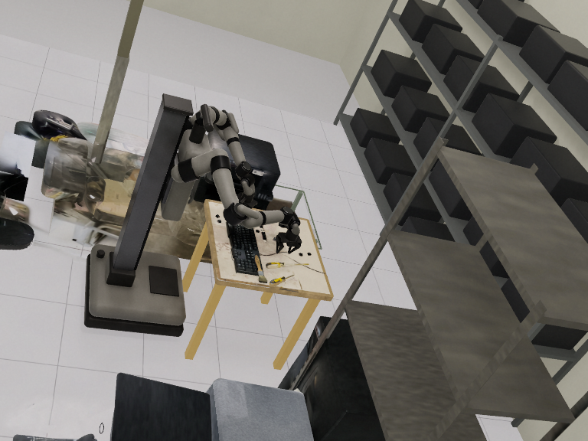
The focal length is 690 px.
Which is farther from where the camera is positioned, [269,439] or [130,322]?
[130,322]

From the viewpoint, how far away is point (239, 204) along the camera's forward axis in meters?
2.842

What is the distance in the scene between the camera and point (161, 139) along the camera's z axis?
9.653ft

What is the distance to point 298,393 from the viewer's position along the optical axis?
2839 mm

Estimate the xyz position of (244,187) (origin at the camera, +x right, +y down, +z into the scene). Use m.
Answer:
(-0.238, -0.161, 3.306)

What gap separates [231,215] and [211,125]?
408 millimetres

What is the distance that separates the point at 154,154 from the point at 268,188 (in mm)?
1047

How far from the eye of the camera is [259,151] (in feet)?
13.037

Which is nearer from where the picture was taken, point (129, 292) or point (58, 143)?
point (129, 292)

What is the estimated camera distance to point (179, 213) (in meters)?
3.178

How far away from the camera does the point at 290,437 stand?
263.6cm

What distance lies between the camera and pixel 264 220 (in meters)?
2.913

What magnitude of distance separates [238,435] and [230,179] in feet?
3.364

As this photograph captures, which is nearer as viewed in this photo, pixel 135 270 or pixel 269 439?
pixel 269 439

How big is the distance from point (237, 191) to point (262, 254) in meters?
0.722

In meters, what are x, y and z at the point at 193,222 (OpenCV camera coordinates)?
(-0.573, 0.011, 3.904)

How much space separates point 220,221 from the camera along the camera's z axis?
3422 millimetres
